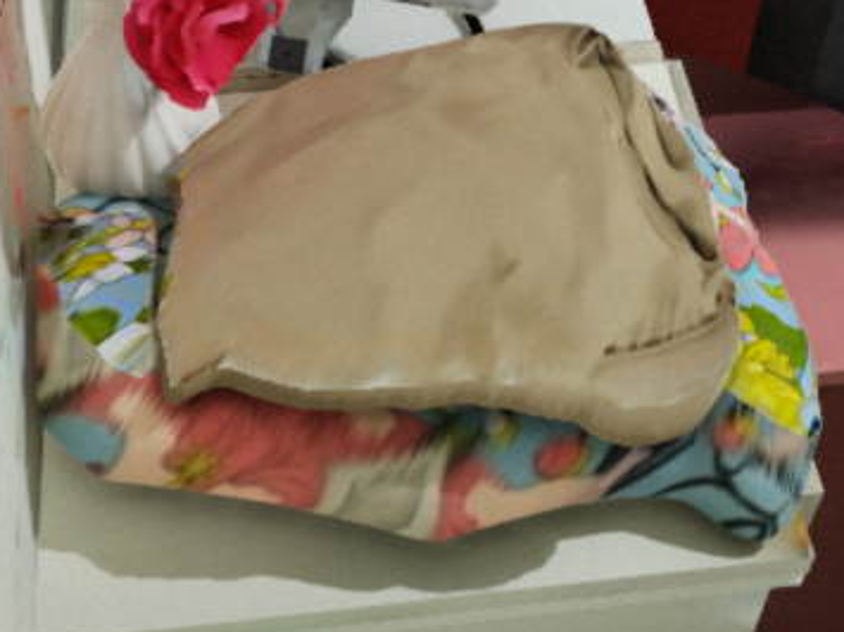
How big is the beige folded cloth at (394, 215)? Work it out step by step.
Physical size ≈ 24.5 cm
Opposite edges: (171, 196), (720, 244)
Size in pixels = √((720 - 171)² + (244 - 196)²) = 551 px
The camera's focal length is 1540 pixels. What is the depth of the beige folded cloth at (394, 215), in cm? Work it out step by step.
Distance from the camera = focal length × physical size / size in pixels = 1540 × 24.5 / 551 = 68.5 cm
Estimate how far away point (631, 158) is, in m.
0.68
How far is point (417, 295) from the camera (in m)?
0.63
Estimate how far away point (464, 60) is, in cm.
71.5
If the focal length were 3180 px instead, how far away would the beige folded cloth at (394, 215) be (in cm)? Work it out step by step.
Distance from the camera = focal length × physical size / size in pixels = 3180 × 24.5 / 551 = 141.4 cm
